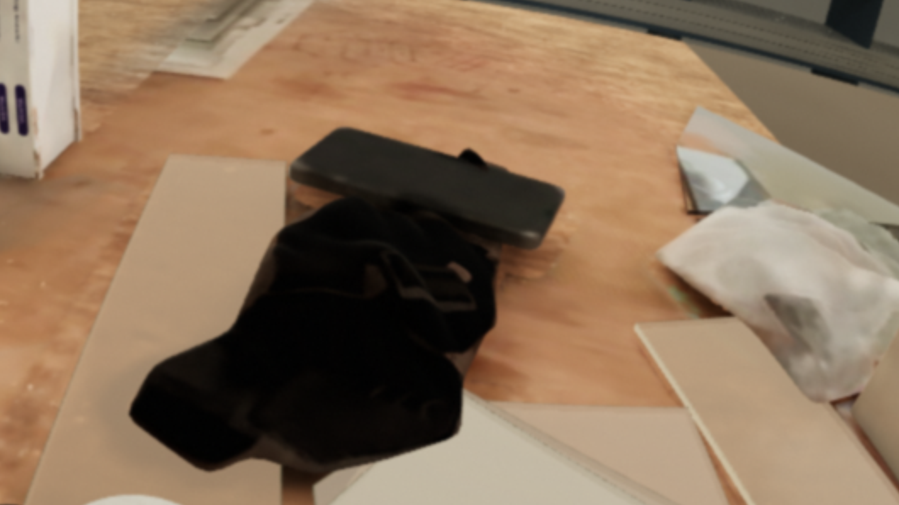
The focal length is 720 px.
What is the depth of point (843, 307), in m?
0.319
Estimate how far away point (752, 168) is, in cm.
54.1
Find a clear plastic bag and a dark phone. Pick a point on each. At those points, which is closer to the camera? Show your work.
Clear plastic bag: pixel (825, 321), depth ~ 31.3 cm
Dark phone: pixel (513, 199), depth ~ 38.4 cm
Compare the depths: 31.3 < 38.4
Closer to the camera: clear plastic bag
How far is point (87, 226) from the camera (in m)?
0.366
